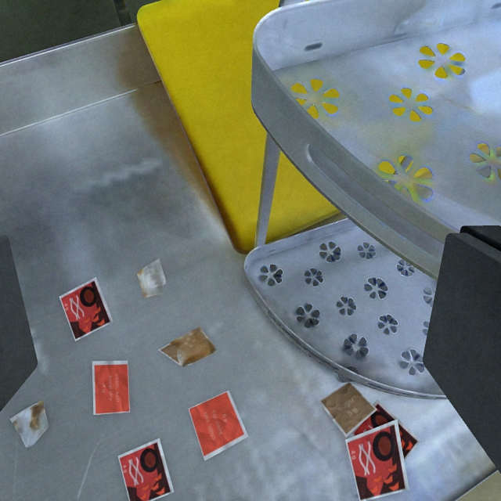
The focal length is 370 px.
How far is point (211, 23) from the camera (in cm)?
50.3
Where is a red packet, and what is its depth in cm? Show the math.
Pixel: (372, 473)
Opposite edges: (351, 467), (403, 454)
Apparent span = sqrt((403 - 351)^2 + (467 - 454)^2) = 54 px
True span: about 5.7 cm
Depth = focal length * true span / apparent span = 370 * 5.7 / 54 = 39.1 cm
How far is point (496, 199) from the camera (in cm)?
17.4
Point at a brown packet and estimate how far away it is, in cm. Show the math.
Pixel: (351, 406)
Opposite edges: (331, 419), (363, 395)
Apparent span = sqrt((363 - 331)^2 + (419 - 395)^2) = 40 px
True span: about 4.5 cm
Depth = focal length * true span / apparent span = 370 * 4.5 / 40 = 41.6 cm
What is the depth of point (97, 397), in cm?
41.5
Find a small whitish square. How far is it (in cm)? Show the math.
Pixel: (148, 282)
Opposite edges: (147, 265), (156, 295)
Apparent span = sqrt((156 - 147)^2 + (295 - 265)^2) = 31 px
True span: about 4.0 cm
Depth = focal length * true span / apparent span = 370 * 4.0 / 31 = 47.7 cm
